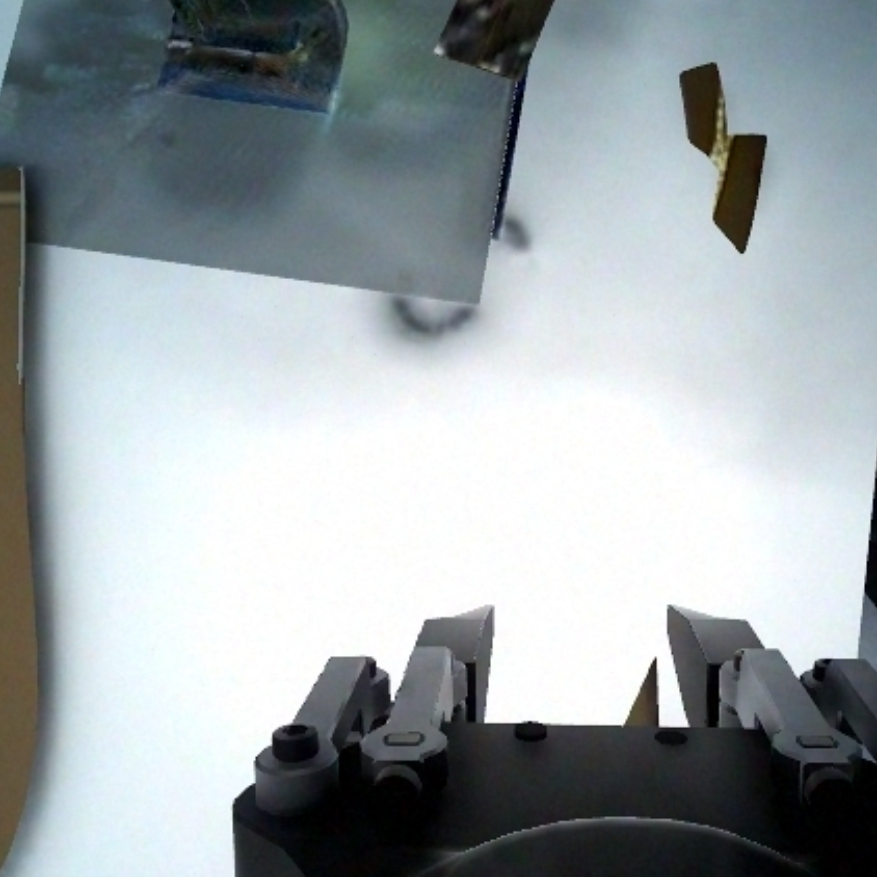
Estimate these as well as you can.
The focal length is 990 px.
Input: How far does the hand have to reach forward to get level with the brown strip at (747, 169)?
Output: Estimated 0.117 metres.
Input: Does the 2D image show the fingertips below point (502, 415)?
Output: Yes.
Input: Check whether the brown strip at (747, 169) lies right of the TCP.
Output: Yes
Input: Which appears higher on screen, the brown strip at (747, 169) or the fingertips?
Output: The brown strip at (747, 169) is higher in the photo.
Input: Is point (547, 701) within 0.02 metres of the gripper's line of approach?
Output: No
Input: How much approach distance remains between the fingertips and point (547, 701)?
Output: Still 0.060 metres.
